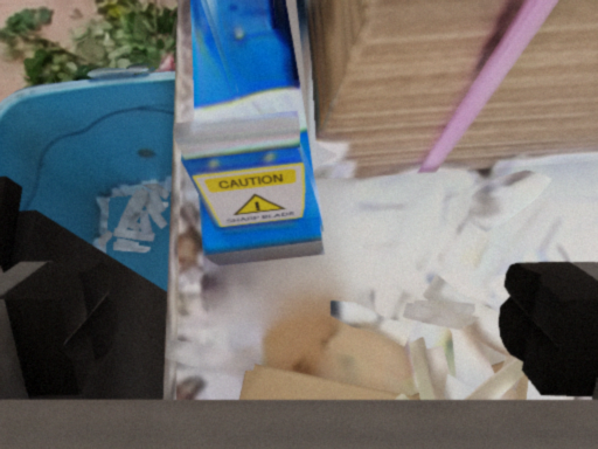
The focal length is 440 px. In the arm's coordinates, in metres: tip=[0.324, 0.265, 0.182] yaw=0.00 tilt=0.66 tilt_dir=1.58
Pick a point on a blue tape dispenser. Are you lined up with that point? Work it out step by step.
Blue tape dispenser: at (247, 223)
Where the gripper would land if lowered vertically: (304, 344)
Offset right in the picture: about -0.028 m
Offset up in the picture: about 0.055 m
Picture right, in the arm's axes = (cos(yaw), sin(yaw)) = (cos(0.00), sin(0.00)) = (1.000, 0.000)
Picture up, in the arm's axes = (-sin(yaw), cos(yaw)) = (0.000, 1.000)
Move = offset right * picture right + offset up * picture up = -0.028 * (1.000, 0.000) + 0.055 * (0.000, 1.000) = (-0.028, 0.055) m
New position = tip + move = (0.324, 0.265) + (-0.028, 0.055) = (0.296, 0.320) m
Distance to move = sqrt((-0.028)^2 + 0.055^2) = 0.062 m
Lined up (within 0.02 m)? 0.062 >= 0.02, so no
